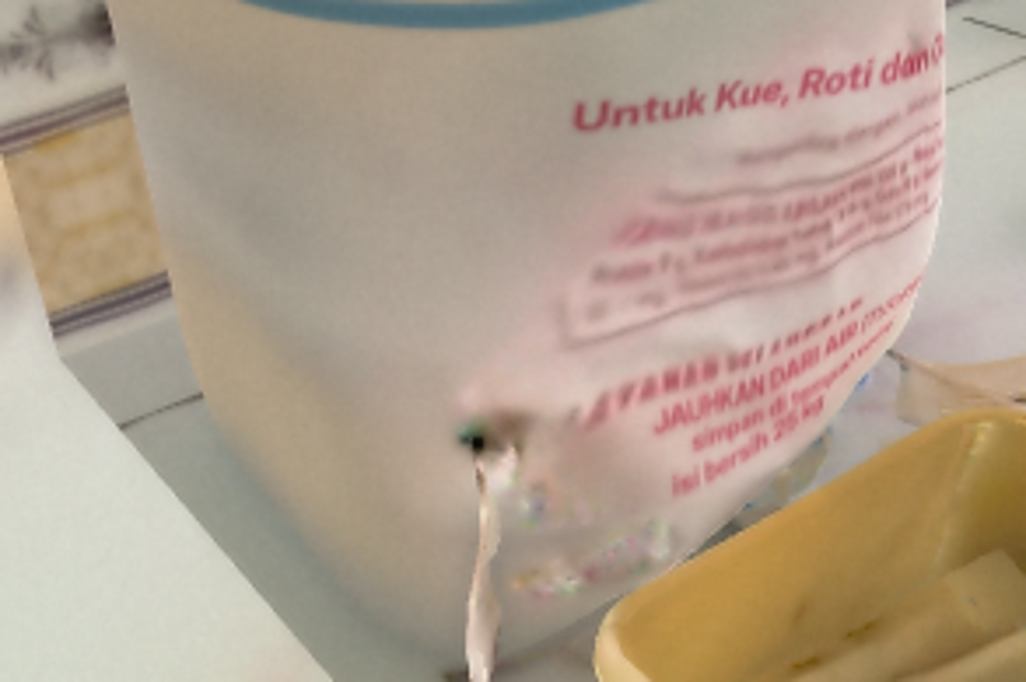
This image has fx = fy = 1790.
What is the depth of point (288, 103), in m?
0.558
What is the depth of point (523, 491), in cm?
56.4
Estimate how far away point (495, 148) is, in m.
0.528
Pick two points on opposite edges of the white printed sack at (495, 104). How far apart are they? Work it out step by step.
Real size ≈ 29.3 cm
Edge pixels: (130, 104), (944, 104)
Apparent size = 944 - 130 = 814 px
